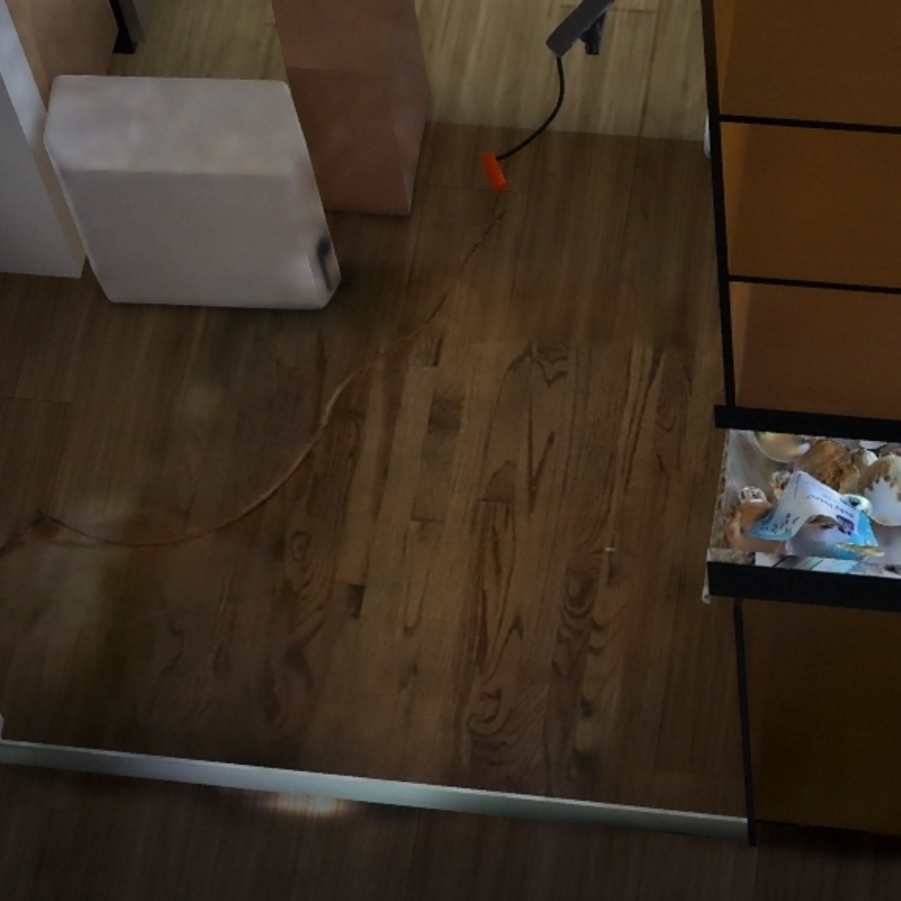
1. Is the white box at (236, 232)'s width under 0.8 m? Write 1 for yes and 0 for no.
1
